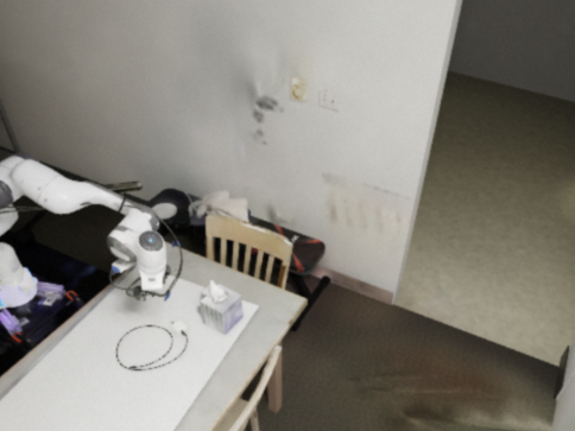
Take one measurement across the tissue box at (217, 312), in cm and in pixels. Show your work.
True size ≈ 18.4 cm
Endpoints: (205, 325), (237, 293)
Size in pixels = √((237 − 205)² + (325 − 293)²) = 45 px
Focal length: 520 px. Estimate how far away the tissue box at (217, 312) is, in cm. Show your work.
Distance from the camera = focal length × true size ÷ size in pixels = 520 × 18.4 ÷ 45 = 212.6 cm
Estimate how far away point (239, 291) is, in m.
2.214
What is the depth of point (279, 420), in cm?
262.7
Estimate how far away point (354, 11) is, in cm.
224.8
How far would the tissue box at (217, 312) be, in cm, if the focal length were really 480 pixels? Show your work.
Distance from the camera = focal length × true size ÷ size in pixels = 480 × 18.4 ÷ 45 = 196.3 cm
